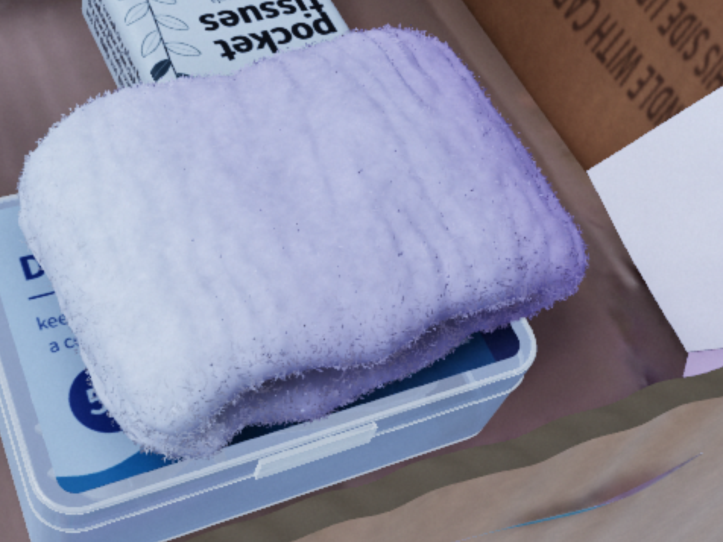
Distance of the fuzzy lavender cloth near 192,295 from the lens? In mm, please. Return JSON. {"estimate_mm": 150}
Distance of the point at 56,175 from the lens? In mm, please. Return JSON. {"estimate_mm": 159}
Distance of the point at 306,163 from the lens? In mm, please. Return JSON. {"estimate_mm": 164}
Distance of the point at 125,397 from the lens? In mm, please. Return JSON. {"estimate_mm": 150}
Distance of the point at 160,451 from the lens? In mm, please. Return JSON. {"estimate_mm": 152}
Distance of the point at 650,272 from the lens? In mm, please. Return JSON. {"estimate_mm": 225}
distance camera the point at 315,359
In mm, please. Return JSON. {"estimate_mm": 153}
